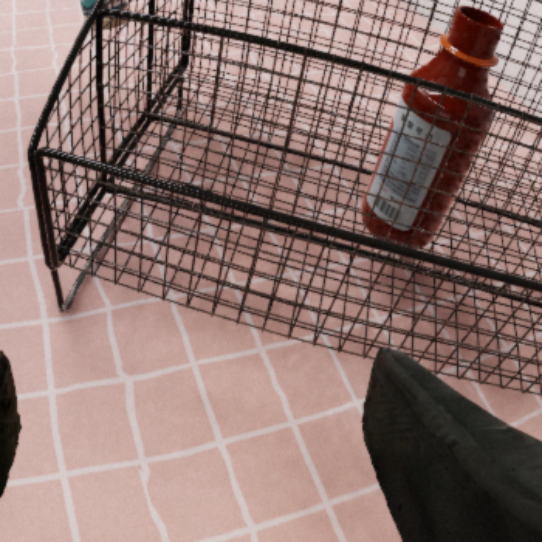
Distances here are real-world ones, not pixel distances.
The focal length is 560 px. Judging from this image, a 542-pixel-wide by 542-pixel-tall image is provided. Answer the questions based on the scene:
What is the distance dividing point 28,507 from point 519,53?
62.8 centimetres

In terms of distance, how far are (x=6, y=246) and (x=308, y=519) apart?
0.786 feet

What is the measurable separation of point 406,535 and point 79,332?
0.237 meters

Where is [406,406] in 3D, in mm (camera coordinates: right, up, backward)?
(25, -25, -98)

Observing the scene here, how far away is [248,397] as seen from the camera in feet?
0.949

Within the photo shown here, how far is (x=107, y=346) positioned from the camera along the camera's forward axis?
29.2 centimetres

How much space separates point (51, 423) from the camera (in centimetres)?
25.6

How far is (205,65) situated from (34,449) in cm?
39.1

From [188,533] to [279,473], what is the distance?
5.4cm

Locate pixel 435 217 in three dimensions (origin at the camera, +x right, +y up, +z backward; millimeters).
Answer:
(93, 28, -303)

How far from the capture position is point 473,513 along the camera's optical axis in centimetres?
7.2

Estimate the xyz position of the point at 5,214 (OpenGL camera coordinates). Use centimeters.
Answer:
(-17.6, 3.6, -33.8)

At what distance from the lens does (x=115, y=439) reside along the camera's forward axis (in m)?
0.259

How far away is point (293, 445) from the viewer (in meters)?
0.276

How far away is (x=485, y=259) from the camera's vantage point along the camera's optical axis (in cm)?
39.3

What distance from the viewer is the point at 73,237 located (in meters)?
0.282

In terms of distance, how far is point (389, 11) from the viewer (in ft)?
2.224
